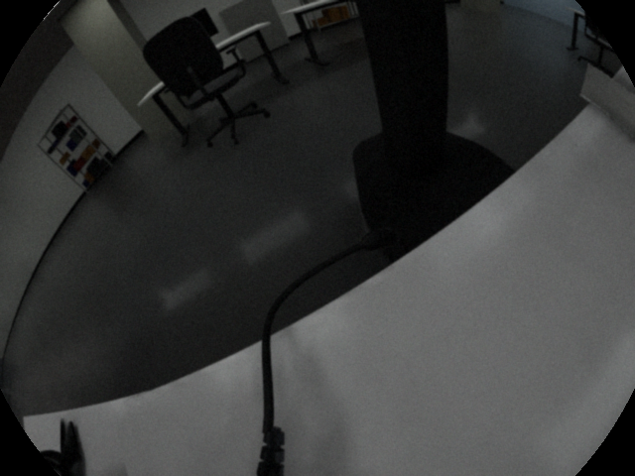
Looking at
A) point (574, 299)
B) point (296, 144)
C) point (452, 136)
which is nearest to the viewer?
point (574, 299)

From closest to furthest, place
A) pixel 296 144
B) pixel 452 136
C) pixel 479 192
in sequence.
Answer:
pixel 479 192 → pixel 452 136 → pixel 296 144

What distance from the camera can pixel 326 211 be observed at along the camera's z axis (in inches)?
44.54

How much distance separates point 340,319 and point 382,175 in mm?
731

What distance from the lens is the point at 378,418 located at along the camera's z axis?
3.22 inches

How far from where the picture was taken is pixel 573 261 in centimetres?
7.8

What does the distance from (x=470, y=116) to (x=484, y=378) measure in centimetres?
163.0

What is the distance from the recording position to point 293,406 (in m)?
0.10

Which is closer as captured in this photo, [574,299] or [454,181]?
[574,299]

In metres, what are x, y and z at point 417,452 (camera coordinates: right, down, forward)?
(0.042, 0.091, 0.068)

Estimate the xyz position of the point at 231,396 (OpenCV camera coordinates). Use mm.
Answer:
(-46, 85, 105)

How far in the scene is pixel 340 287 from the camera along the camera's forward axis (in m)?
0.92

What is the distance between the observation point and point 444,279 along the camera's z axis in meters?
0.10

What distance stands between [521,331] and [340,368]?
0.287ft

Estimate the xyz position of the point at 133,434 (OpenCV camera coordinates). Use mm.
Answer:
(-140, 150, 101)

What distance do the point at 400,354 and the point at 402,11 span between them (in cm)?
54.7

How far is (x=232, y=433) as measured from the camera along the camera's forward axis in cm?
9.3

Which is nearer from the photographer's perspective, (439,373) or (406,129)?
(439,373)

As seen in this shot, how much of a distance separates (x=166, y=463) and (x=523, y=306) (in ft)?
0.75

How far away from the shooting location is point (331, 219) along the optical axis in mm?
1099

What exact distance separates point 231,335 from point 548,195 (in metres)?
1.10

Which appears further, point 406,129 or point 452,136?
point 452,136

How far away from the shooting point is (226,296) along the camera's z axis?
107.0cm
